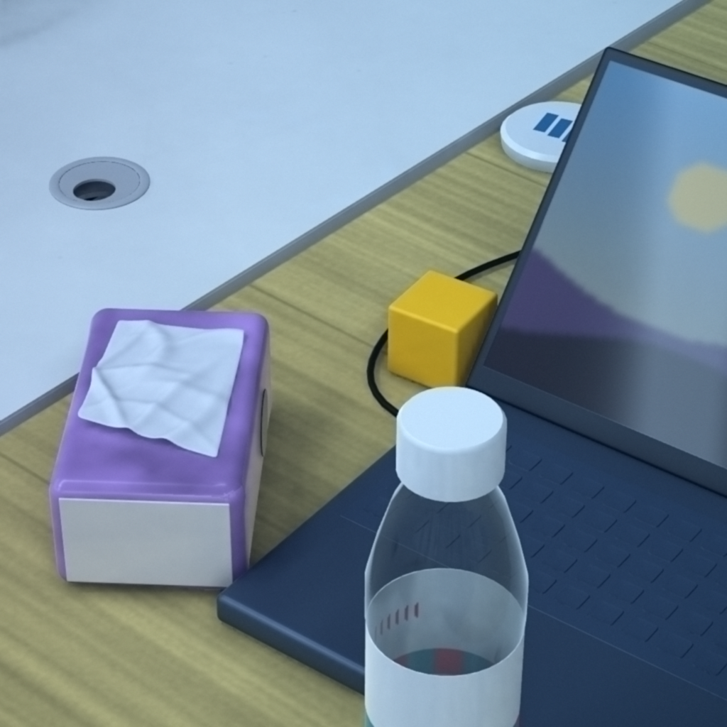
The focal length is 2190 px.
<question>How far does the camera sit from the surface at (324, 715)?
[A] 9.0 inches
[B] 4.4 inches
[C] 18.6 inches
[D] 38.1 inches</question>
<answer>[D]</answer>
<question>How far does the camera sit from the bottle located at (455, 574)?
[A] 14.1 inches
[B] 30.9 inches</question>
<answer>[B]</answer>
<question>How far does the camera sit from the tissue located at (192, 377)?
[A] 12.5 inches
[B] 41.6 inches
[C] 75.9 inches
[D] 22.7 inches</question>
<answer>[B]</answer>
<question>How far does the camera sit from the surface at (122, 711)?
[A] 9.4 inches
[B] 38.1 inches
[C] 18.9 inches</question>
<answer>[B]</answer>
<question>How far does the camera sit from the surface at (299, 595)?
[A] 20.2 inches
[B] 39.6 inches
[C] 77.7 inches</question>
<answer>[B]</answer>
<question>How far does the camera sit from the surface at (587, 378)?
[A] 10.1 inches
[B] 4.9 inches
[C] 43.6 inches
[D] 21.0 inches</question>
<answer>[C]</answer>
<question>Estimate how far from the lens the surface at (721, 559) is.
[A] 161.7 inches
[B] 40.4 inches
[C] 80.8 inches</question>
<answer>[B]</answer>
